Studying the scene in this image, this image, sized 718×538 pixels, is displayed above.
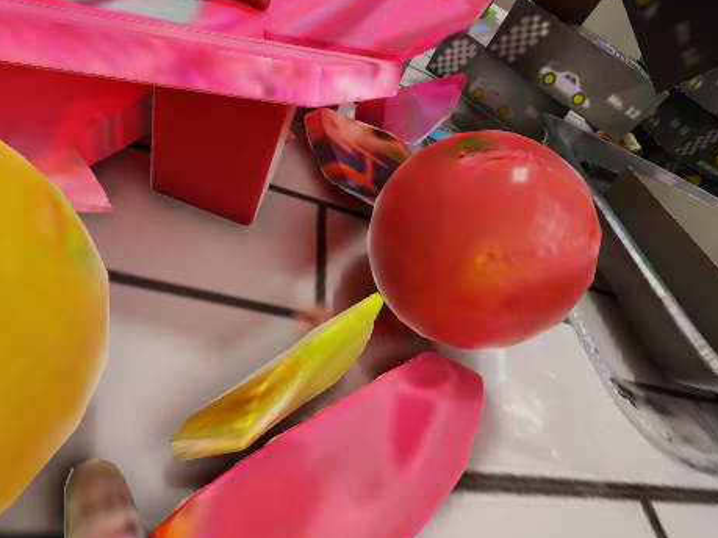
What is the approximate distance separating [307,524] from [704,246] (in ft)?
1.210

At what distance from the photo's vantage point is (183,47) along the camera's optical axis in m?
0.058

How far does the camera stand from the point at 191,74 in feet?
0.197

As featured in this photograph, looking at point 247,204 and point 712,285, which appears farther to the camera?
point 712,285

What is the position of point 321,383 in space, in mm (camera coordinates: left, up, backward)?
(9, -28, -88)

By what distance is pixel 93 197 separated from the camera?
4.01 inches

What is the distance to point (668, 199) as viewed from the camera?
262 mm

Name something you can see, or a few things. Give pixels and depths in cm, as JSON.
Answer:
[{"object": "red ball", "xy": [527, 213], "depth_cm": 8.4}, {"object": "dark car kit box", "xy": [579, 72], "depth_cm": 27.1}]

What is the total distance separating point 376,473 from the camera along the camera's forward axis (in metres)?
0.086

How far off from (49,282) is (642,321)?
0.234m

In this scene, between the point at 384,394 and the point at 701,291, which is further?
the point at 701,291

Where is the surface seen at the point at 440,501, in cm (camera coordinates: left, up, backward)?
(-2.0, -5.7, -9.2)

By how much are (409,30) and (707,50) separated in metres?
0.172

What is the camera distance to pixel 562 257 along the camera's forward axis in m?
0.086

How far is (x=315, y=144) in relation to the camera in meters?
0.162

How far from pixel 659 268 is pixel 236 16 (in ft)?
0.797

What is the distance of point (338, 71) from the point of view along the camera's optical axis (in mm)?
65
